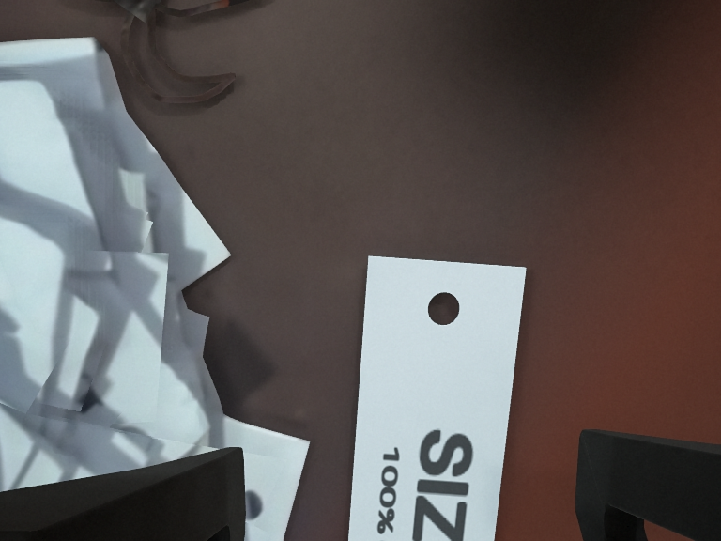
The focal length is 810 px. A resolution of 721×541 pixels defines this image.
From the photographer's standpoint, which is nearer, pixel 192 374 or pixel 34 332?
pixel 34 332

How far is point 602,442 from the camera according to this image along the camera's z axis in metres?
0.116

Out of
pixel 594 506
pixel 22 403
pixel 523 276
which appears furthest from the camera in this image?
pixel 523 276

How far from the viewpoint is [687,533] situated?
3.51 inches

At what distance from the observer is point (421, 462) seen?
184mm

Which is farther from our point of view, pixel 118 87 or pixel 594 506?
pixel 118 87

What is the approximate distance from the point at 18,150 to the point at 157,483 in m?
0.096

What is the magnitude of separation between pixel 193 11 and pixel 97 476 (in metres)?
0.105

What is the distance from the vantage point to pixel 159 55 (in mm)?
164

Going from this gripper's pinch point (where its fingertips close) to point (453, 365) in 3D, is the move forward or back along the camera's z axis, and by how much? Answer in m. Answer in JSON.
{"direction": "forward", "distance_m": 0.048}

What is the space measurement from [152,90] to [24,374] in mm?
62

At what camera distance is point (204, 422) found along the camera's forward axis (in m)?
0.176

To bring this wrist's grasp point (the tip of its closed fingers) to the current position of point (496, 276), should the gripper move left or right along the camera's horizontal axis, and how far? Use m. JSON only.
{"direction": "right", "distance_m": 0.021}

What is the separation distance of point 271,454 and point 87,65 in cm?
9.3

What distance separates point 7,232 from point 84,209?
15 millimetres

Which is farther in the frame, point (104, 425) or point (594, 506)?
point (104, 425)

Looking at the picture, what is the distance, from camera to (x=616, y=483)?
0.361 feet

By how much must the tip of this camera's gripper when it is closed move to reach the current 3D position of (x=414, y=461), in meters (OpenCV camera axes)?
(0.004, 0.010, 0.053)

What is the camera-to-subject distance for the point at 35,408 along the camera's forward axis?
0.510ft

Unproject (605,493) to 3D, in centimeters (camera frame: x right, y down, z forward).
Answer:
(3.5, 3.2, 11.4)

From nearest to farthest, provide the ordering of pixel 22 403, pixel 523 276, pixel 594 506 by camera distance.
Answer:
1. pixel 594 506
2. pixel 22 403
3. pixel 523 276

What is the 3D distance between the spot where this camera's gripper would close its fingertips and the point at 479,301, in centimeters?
5.5

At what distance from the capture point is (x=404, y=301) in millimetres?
175

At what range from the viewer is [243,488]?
129 millimetres

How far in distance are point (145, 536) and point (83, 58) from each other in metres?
0.117

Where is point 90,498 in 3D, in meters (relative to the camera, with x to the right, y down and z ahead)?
(-0.024, 0.020, 0.071)

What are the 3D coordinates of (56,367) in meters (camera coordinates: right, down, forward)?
(-0.058, 0.019, 0.155)
